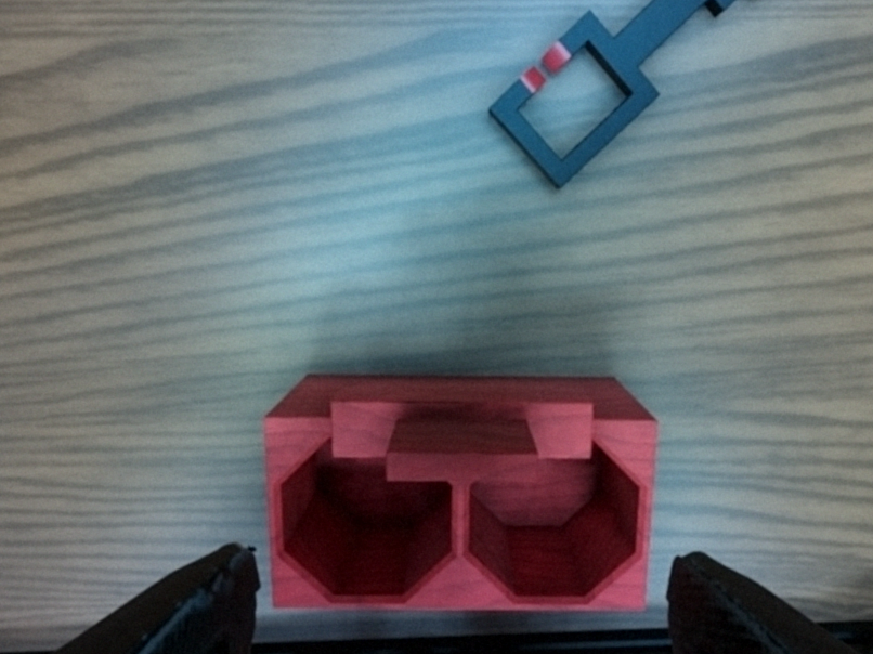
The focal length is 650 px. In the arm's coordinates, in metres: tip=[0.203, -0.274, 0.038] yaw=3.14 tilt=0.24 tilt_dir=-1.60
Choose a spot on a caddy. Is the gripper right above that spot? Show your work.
Caddy: at (459, 448)
Spot straight below the gripper: (464, 438)
Offset right in the image ≈ -0.001 m
Offset up in the image ≈ 0.011 m
Image right, in the arm's axes = (cos(yaw), sin(yaw)) = (cos(3.14), sin(3.14)) = (-1.000, 0.002)
Image up, in the arm's axes = (-sin(yaw), cos(yaw)) = (-0.002, -1.000)
Move = offset right × image right + offset up × image up = -0.001 × (-1.000, 0.002) + 0.011 × (-0.002, -1.000) = (0.001, -0.011) m
Goal = tip + move = (0.203, -0.274) + (0.001, -0.011) = (0.204, -0.285) m
Length of the move = √(0.001² + (-0.011)²) = 0.011 m
Lined up (within 0.02 m)? 0.011 < 0.02, so yes
